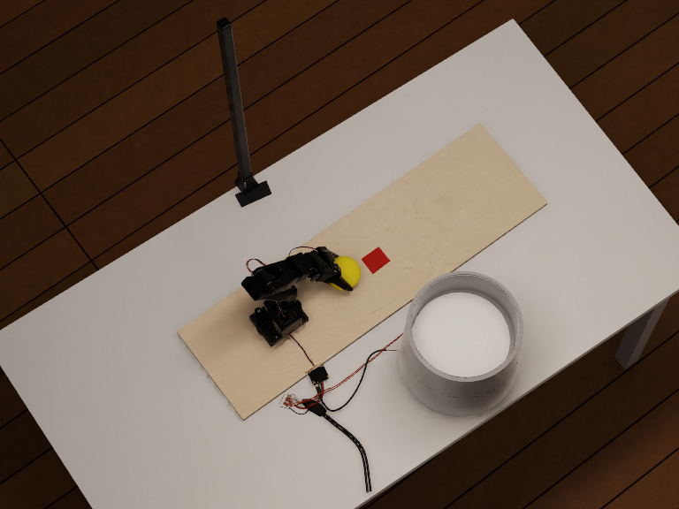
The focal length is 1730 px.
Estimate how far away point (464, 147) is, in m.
3.90
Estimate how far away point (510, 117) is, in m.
3.95
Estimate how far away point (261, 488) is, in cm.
360.8
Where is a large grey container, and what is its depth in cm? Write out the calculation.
Location: (469, 311)
Opposite edges: (403, 332), (519, 355)
Size in the image = √((519 - 403)² + (355 - 332)²) = 118 px
Physical size ≈ 24.1 cm
Depth = focal length × physical size / size in the image = 1730 × 24.1 / 118 = 353.3 cm
